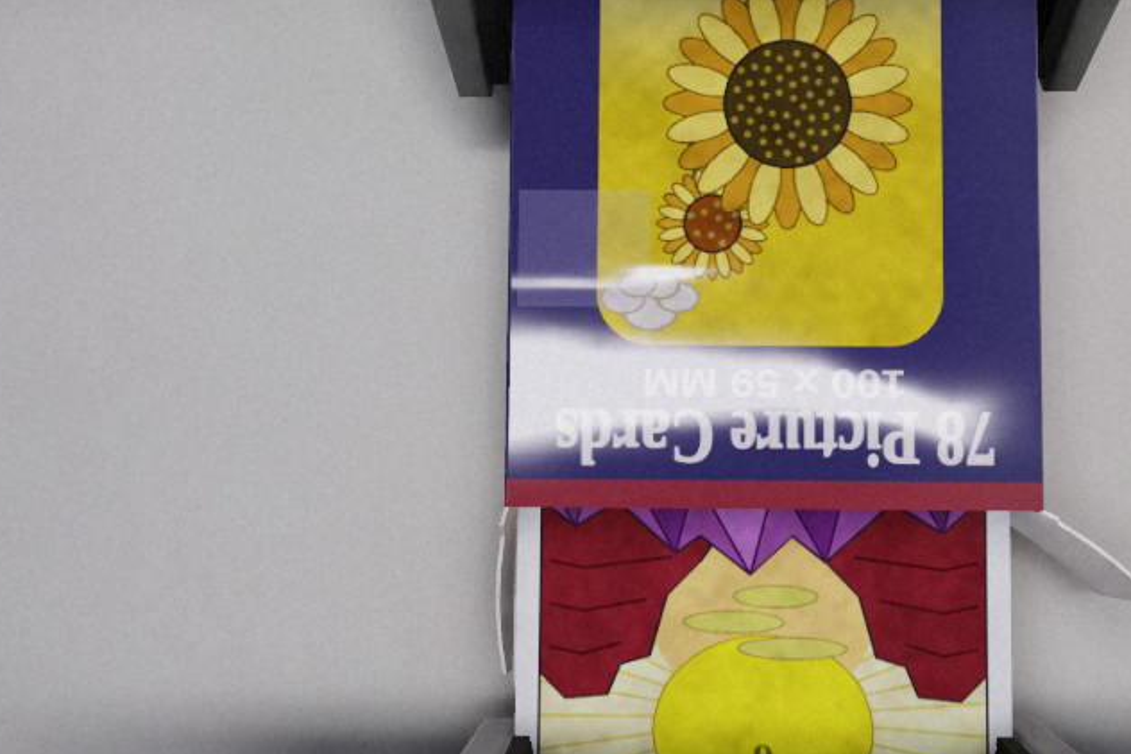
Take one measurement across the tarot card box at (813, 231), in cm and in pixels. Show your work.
Actual size ≈ 5.9 cm
Endpoints: (508, 263), (1039, 208)
Size in the image = √((1039 − 508)² + (263 − 208)²) = 534 px
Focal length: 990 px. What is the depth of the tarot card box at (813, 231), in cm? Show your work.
Depth = focal length × actual size / size in the image = 990 × 5.9 / 534 = 10.9 cm
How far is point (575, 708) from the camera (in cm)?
11.7
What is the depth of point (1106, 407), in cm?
13.8
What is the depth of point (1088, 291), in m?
0.14
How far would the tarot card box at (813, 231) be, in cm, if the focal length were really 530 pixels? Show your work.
Depth = focal length × actual size / size in the image = 530 × 5.9 / 534 = 5.9 cm
